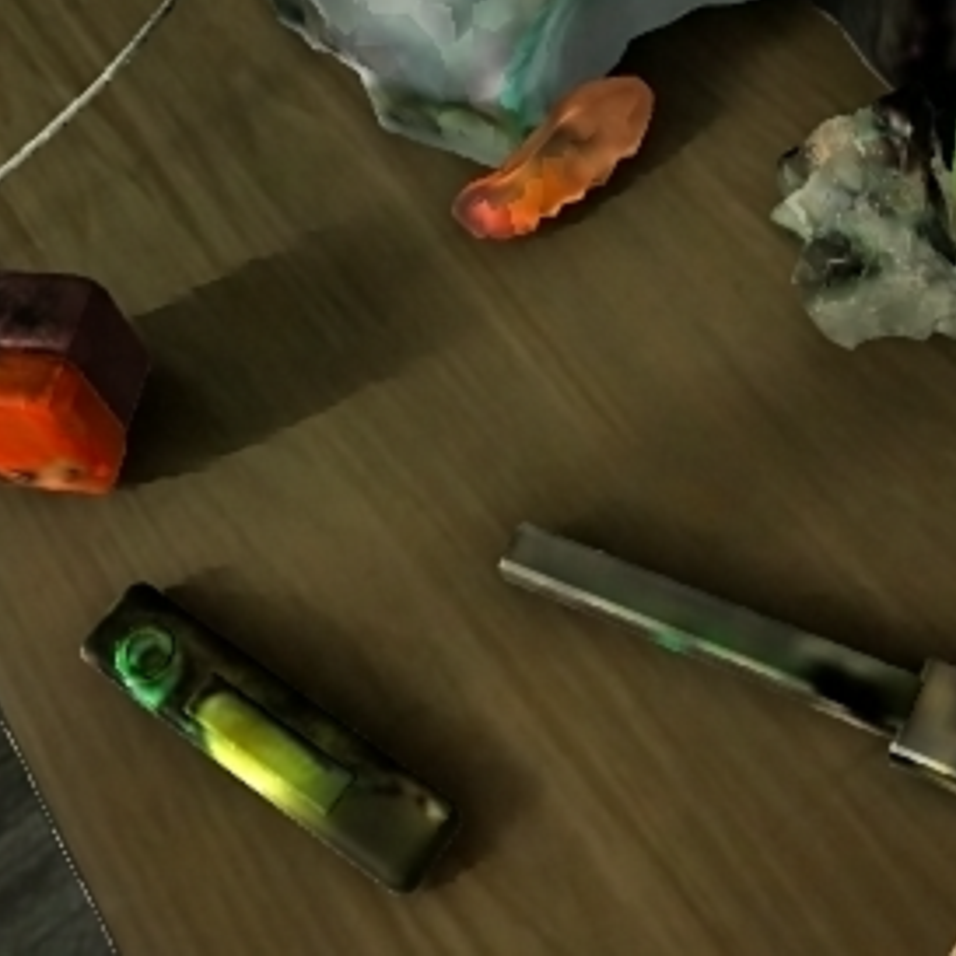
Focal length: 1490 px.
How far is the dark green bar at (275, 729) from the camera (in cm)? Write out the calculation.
Actual size ≈ 2.5 cm
Opposite edges: (241, 776), (303, 693)
Size in pixels = √((303 − 241)² + (776 − 693)²) = 104 px
Distance = focal length × actual size ÷ size in pixels = 1490 × 2.5 ÷ 104 = 35.8 cm
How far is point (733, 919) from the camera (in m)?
0.341
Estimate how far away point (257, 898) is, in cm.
36.0
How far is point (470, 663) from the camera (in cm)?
38.0
